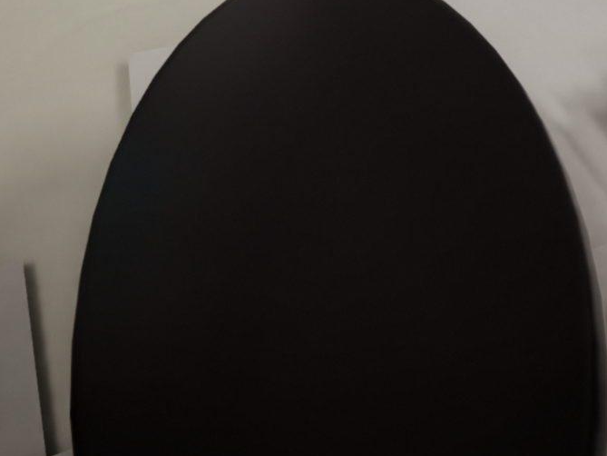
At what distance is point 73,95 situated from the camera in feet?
0.487

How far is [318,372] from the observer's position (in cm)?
6.4

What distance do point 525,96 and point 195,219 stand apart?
1.87 inches

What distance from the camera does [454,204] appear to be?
7.5 cm

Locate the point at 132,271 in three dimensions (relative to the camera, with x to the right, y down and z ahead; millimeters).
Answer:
(-19, 5, 72)

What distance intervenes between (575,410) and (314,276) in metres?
0.030

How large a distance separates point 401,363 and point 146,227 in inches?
1.32

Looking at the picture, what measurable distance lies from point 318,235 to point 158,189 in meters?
0.021

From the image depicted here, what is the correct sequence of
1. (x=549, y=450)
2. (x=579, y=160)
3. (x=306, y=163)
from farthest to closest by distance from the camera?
(x=579, y=160) > (x=306, y=163) > (x=549, y=450)

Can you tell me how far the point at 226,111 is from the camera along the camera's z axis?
0.085m

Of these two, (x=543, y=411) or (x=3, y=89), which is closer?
(x=543, y=411)

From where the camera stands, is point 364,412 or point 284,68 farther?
point 284,68

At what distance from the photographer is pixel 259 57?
91 mm

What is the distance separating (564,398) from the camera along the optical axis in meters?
0.061

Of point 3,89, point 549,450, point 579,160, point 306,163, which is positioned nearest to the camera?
point 549,450

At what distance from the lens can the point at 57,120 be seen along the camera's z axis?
0.474 feet

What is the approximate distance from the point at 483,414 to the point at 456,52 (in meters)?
0.053

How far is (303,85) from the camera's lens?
0.087 m

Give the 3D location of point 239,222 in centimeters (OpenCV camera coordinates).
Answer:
(-0.7, -0.1, 7.5)

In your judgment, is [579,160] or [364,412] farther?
[579,160]

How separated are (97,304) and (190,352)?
0.039ft

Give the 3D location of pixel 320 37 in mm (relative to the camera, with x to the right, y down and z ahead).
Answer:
(3, -28, 93)

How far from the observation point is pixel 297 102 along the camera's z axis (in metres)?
0.086
